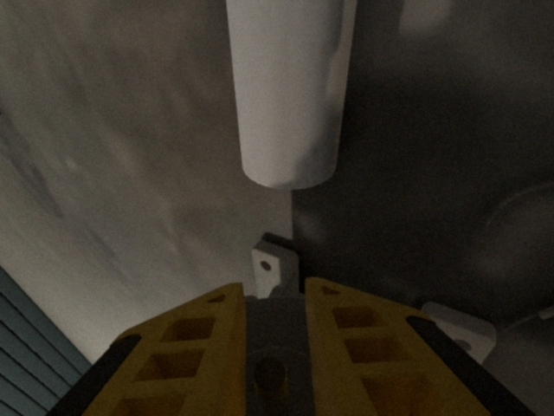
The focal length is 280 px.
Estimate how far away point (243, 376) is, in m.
0.078
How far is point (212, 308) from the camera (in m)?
0.071
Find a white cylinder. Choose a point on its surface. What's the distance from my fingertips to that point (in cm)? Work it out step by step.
Where the fingertips would meet: pixel (274, 289), depth ≈ 9.3 cm
White cylinder: pixel (274, 41), depth ≈ 8.2 cm
Forward = object depth − fingertip depth = 8.2 − 9.3 = -1.1 cm
Right of the fingertips ≈ 0.0 cm
Down from the fingertips ≈ -7.6 cm
Total distance = √(forward² + right² + down²) = √((-1.1)² + 0.0² + (-7.6)²) = 7.7 cm
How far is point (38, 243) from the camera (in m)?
0.653
